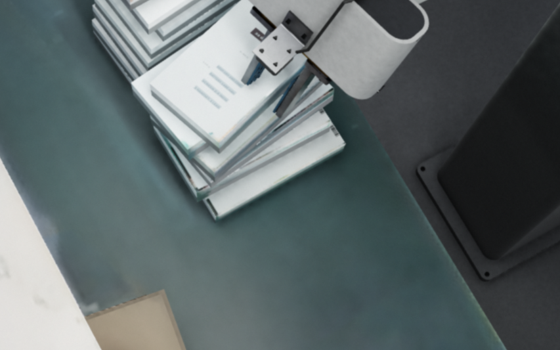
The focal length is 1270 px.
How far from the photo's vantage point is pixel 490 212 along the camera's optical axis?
1.532 metres

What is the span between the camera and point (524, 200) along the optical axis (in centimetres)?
141.9

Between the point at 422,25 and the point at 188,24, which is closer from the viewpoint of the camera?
the point at 422,25

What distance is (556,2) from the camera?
5.741 ft

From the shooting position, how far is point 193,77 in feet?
3.810

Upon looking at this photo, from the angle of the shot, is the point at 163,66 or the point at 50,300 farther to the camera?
the point at 163,66

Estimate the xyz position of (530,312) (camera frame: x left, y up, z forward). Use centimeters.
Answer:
(-32.0, -17.5, 162.1)

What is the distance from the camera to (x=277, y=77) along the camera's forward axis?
116.3 cm

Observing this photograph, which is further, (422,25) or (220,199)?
(220,199)

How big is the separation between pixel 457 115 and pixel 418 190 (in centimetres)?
11.8

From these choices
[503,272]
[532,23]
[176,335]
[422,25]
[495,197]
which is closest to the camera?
[422,25]

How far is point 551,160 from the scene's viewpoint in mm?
1306

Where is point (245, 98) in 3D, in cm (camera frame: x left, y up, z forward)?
(3.2, 7.0, 115.4)

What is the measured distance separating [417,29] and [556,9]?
0.219 metres

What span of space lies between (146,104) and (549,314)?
2.253ft

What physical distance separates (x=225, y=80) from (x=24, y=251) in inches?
14.77

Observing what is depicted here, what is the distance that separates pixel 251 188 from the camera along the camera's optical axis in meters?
1.264

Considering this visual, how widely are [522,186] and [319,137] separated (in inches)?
10.34

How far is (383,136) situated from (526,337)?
318 millimetres

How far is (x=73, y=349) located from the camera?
0.816m

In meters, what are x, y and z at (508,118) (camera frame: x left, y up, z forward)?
(-0.244, 0.060, 1.353)

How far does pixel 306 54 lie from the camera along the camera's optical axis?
3.464 ft

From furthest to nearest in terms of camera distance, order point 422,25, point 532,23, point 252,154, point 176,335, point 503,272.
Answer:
point 532,23 > point 503,272 > point 252,154 > point 176,335 > point 422,25
